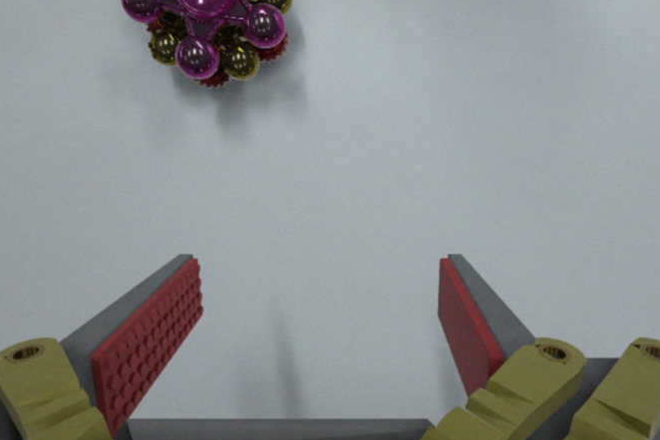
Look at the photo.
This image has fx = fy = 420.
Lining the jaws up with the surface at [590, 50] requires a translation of 14.3 centimeters to the right and 9.0 centimeters up.
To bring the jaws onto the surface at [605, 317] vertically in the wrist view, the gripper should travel 6.5 centimeters down.
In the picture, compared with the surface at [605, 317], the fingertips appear higher.
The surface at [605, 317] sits 25.2 centimeters from the camera.
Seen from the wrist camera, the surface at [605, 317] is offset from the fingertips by 16.0 centimeters to the right.
